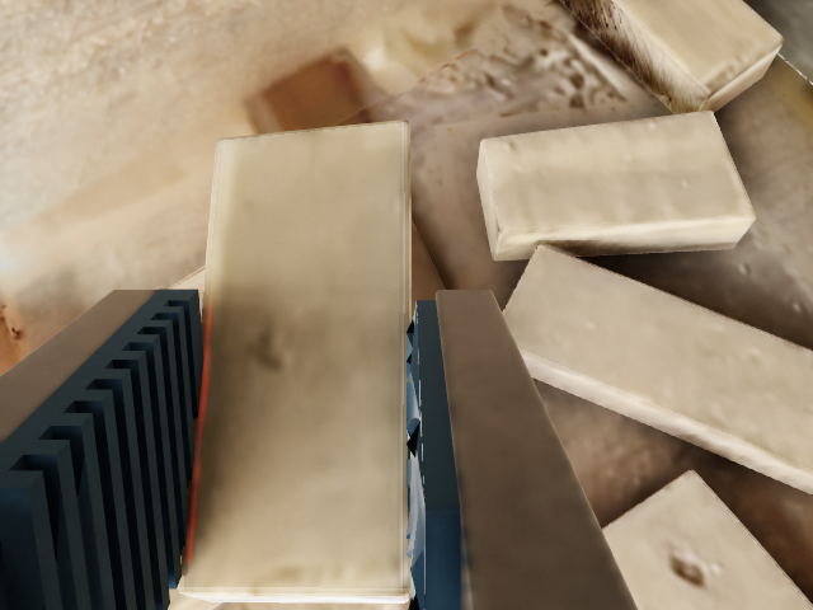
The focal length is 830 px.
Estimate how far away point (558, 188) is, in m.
0.157
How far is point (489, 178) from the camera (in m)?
0.158
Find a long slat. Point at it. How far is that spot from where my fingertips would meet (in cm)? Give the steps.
Where the fingertips would meet: at (305, 398), depth ≈ 8.8 cm
Long slat: at (727, 407), depth ≈ 14.4 cm
Forward = object depth - fingertip depth = 14.4 - 8.8 = 5.6 cm
Right of the fingertips ≈ 6.6 cm
Down from the fingertips ≈ 0.8 cm
Straight-line distance = sqrt(forward^2 + right^2 + down^2) = sqrt(5.6^2 + 6.6^2 + 0.8^2) = 8.7 cm
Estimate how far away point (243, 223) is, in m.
0.093
